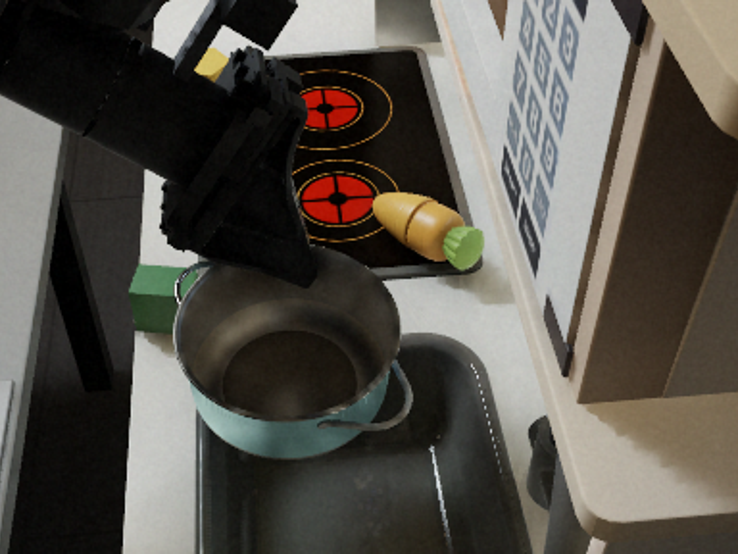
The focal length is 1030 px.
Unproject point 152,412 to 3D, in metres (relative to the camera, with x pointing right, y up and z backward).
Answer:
(-0.131, -0.082, -0.619)

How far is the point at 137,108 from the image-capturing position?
49.7cm

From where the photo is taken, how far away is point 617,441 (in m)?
0.284

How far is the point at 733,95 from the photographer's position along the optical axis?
171mm

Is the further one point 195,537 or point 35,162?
point 35,162

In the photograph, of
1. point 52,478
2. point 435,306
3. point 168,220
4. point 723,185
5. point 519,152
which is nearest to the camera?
point 723,185

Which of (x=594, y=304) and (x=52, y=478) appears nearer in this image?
(x=594, y=304)

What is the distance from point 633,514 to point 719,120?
0.417ft

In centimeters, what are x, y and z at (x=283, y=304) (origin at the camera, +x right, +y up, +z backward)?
(-5.2, -1.7, -61.9)

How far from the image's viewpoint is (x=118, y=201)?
5.254 ft

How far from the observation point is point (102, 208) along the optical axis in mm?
1588

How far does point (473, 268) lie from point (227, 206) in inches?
8.91

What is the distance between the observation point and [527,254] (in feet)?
1.074

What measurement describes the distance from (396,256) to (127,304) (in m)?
0.818

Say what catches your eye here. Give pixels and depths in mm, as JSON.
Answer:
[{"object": "pot", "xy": [275, 354], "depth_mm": 600}, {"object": "carrot", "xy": [393, 212], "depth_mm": 702}, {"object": "microwave", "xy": [579, 50], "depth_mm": 258}]

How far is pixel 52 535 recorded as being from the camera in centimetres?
118.4

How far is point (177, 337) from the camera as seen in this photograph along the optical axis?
0.541m

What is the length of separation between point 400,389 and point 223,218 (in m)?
0.192
